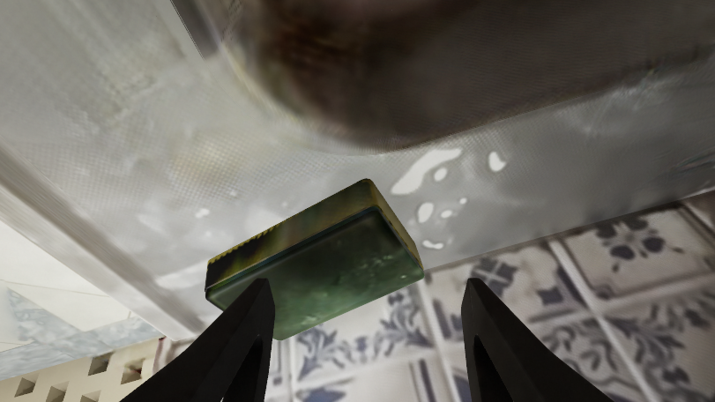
How much does the wrist need to advance for the fingertips to be even with the point at <188, 22>, in metres? Return JSON. -> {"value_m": 0.078}
State the lateral offset of the point at <188, 22> with respect to the gripper tips. (Unit: metres) Return JSON. Use signs: + is right. -> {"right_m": -0.061}
Depth to the point at <207, 0>, please. (Unit: metres) Return JSON. -> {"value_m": 0.148}
In which lateral direction, left or right, does the point at <207, 0> sit relative to the gripper? Return JSON. -> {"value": "left"}
